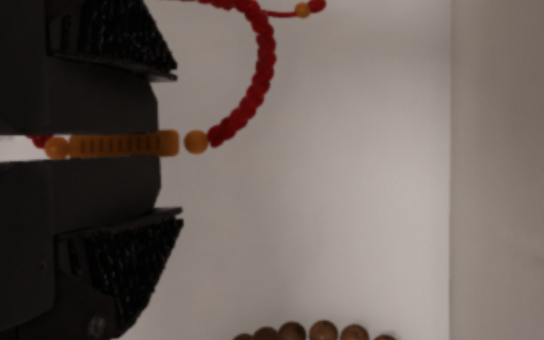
Operator: What distance is the surface at (5, 81) from the camera at? Report lengths in mm.
Robot: Looking through the camera, the surface at (5, 81) is about 126 millimeters away.
Operator: Depth estimate for the surface at (329, 78), please. Report lengths in mm.
Robot: As far as I can tell, the surface at (329, 78) is 236 millimeters from the camera.
Operator: How far are the surface at (95, 335) and the surface at (385, 292) from each other? Report lengths in mm.
Robot: Between the surface at (95, 335) and the surface at (385, 292), the distance is 110 millimeters.
Operator: Let me know the depth of the surface at (213, 129). Report lengths in mm.
Robot: Along the camera's viewing axis, the surface at (213, 129) is 200 millimeters out.
